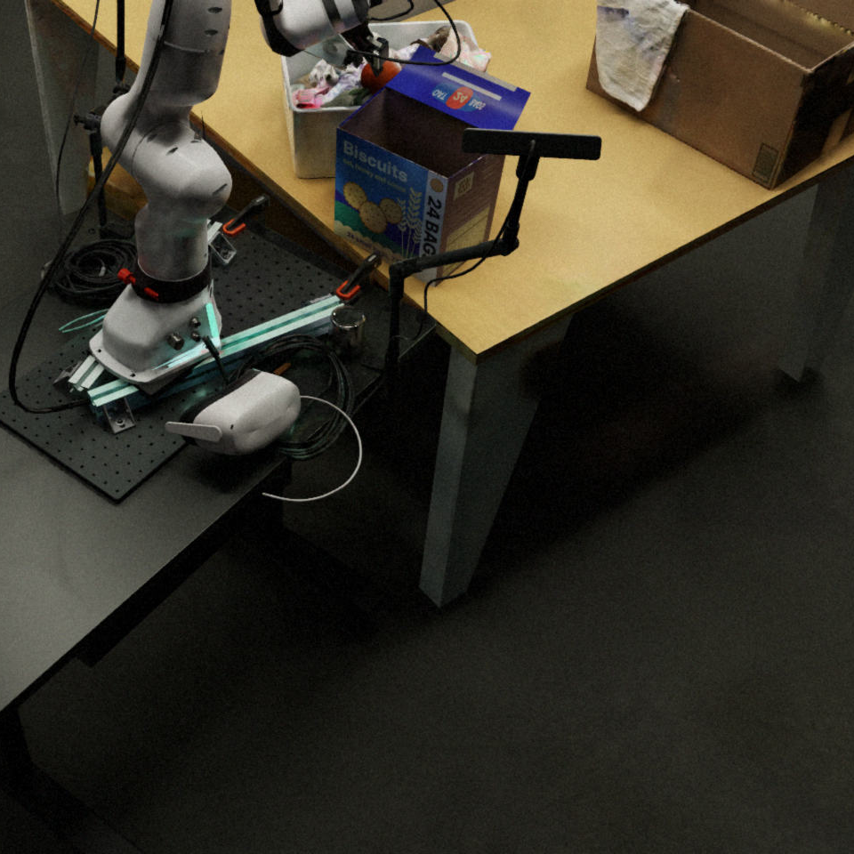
Query: How long is the white headset @ (229, 430) in actual size?
a. 0.2 m
b. 0.4 m
Result: a
Query: How wide must the gripper open to fit around the white headset @ (229, 430)?
a. 0.4 m
b. 0.1 m
c. 0.2 m
d. 0.3 m
Result: b
